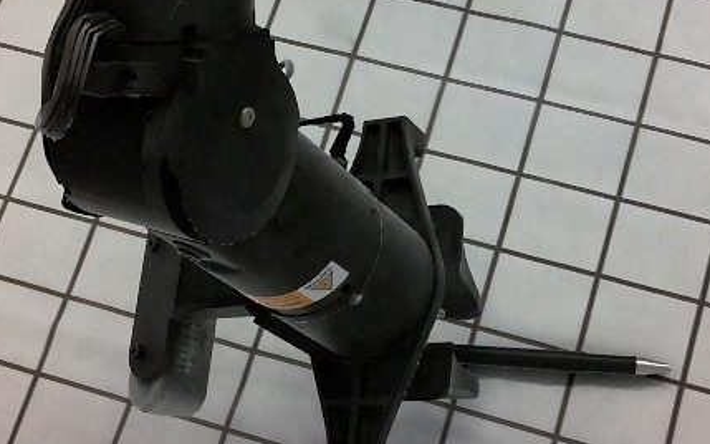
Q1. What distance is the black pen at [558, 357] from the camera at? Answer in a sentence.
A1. I'd say 0.638 m.

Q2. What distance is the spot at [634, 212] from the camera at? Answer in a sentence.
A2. I'd say 0.669 m.

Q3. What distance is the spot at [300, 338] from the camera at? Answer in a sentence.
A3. I'd say 0.541 m.

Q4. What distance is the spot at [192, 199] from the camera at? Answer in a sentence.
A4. I'd say 0.414 m.

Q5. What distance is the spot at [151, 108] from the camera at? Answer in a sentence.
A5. I'd say 0.415 m.

